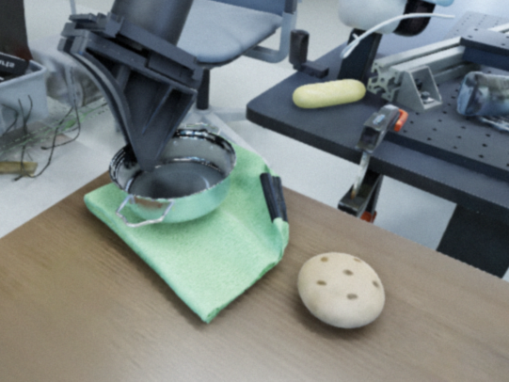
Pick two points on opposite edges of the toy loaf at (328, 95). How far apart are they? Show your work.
Actual size ≈ 2.9 cm
Opposite edges: (327, 81), (330, 105)
Size in the image = sqrt((330 - 327)^2 + (105 - 81)^2) = 24 px
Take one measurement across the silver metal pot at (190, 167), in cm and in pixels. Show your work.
Actual size ≈ 9.3 cm
Opposite edges: (113, 183), (235, 165)
Size in the image = sqrt((235 - 113)^2 + (183 - 165)^2) = 123 px
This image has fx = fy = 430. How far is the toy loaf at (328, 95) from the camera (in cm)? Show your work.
Distance = focal length * actual size / size in the image = 430 * 2.9 / 24 = 52.0 cm
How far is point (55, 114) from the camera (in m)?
1.88
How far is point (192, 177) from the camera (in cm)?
36.7
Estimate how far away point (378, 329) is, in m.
0.28
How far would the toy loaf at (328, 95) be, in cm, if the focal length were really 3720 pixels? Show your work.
Distance = focal length * actual size / size in the image = 3720 * 2.9 / 24 = 449.5 cm
